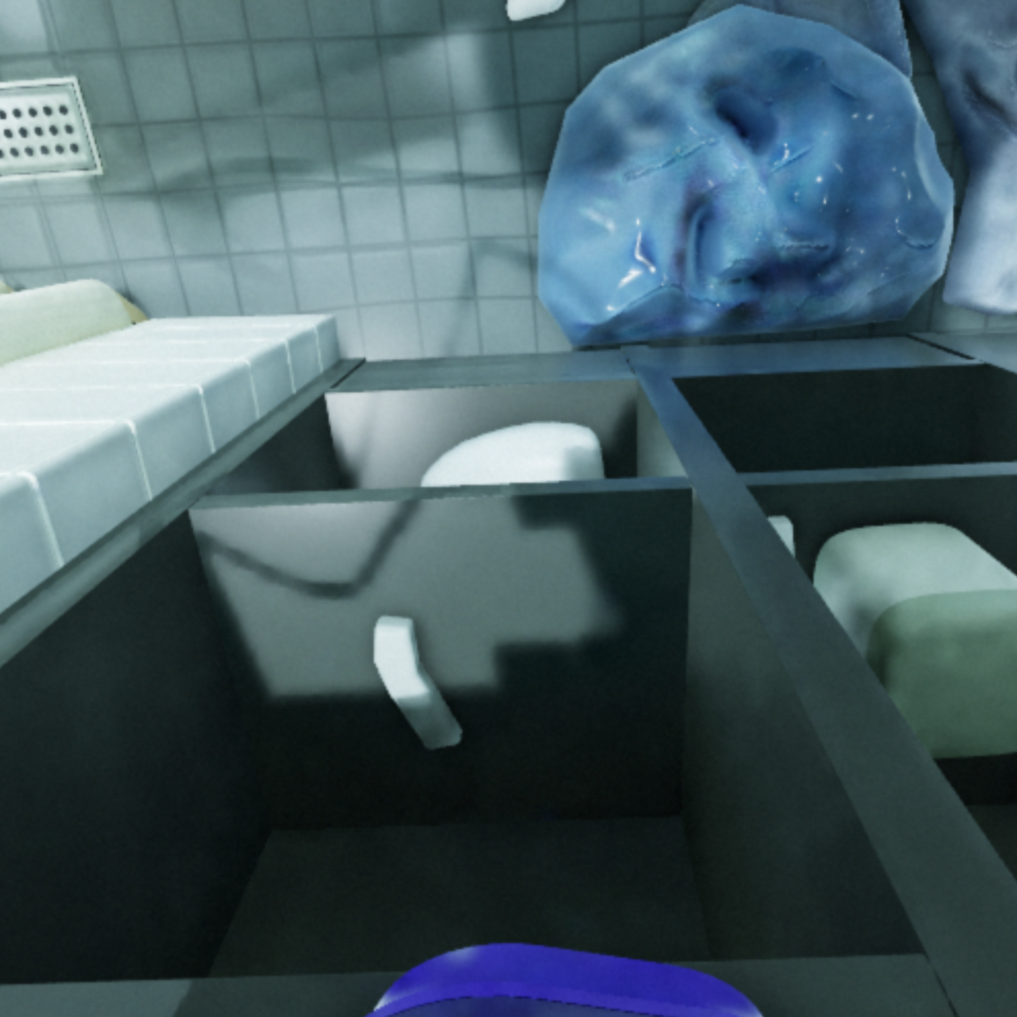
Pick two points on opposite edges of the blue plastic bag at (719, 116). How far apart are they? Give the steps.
Physical span ≈ 25.2 cm
Endpoints: (561, 128), (917, 103)
Span in pixels = sqrt((917 - 561)^2 + (128 - 103)^2) = 357 px
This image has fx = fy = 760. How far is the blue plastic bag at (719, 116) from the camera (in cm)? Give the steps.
Distance = focal length * physical span / span in pixels = 760 * 25.2 / 357 = 53.6 cm
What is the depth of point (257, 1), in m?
0.577
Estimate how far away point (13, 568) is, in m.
0.270
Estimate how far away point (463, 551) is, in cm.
35.8
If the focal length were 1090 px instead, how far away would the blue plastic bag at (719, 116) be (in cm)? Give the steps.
Distance = focal length * physical span / span in pixels = 1090 * 25.2 / 357 = 76.9 cm
